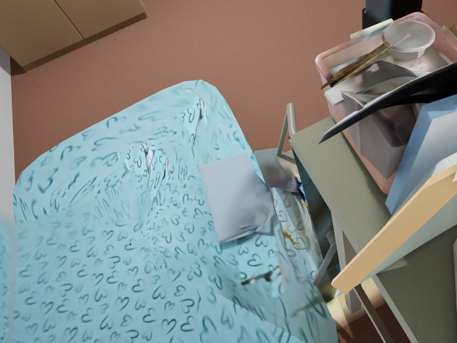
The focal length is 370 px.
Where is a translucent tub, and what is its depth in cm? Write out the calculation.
Position in the image: (410, 46)
Edges: (385, 45), (435, 34)
Size in the image = √((435 - 385)² + (45 - 34)²) = 51 px
True size ≈ 8.2 cm
Depth = focal length · true size / size in the image = 370 · 8.2 / 51 = 59.5 cm
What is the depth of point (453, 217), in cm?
53.8
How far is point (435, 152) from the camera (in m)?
0.467
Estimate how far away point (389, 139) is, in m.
0.451
